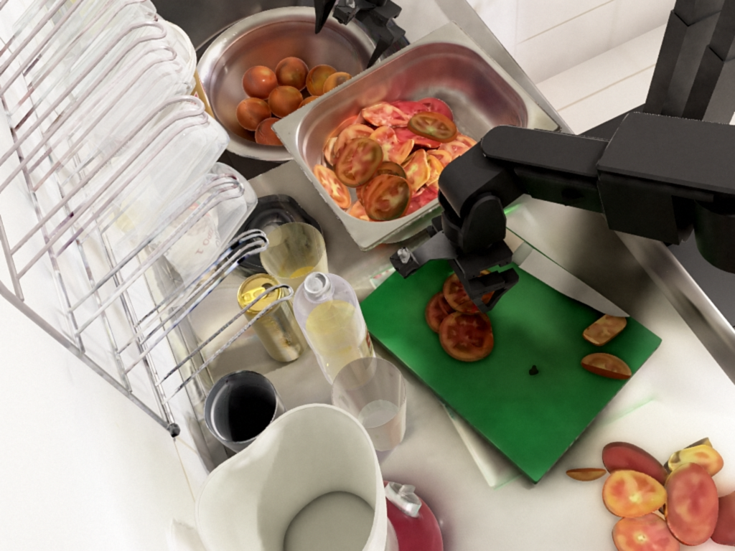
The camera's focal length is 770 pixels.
Next, the distance between the wire wall rack near (x=53, y=129) and the kitchen knife near (x=539, y=263). (Unit: inches) 26.8 inches
I want the one farther from the camera, the kitchen knife near (x=539, y=263) or the wire wall rack near (x=53, y=129). the kitchen knife
Which is nearer in depth, the surface at (x=493, y=286) or the surface at (x=634, y=116)? the surface at (x=634, y=116)
